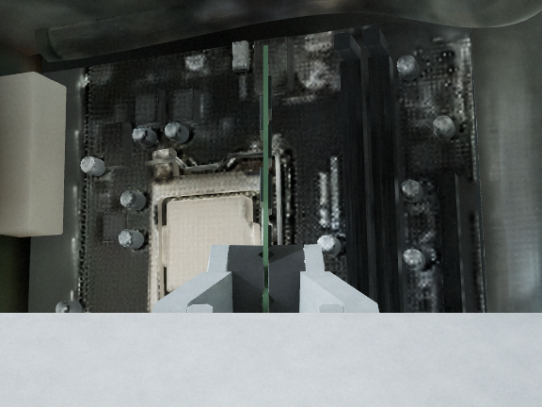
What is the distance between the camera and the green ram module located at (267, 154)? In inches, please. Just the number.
7.9
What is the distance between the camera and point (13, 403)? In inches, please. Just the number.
5.2
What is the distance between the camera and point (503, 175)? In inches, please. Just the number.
9.8
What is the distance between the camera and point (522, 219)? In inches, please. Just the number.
9.6
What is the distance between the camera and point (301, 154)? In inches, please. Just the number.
10.4
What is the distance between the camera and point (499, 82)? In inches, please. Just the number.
10.0
